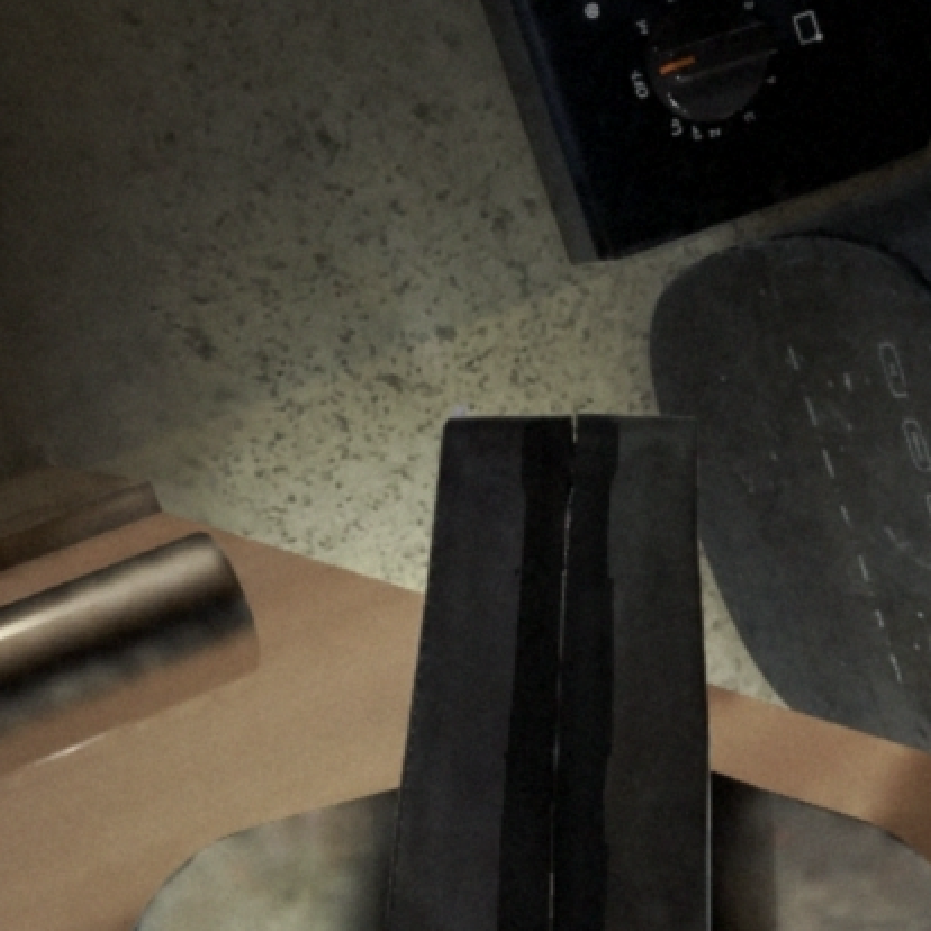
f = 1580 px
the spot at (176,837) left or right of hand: left
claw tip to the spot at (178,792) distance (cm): 10.9
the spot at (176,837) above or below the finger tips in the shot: below
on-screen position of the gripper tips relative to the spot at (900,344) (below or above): below
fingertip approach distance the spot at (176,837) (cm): 2.8
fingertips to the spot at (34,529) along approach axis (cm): 24.4
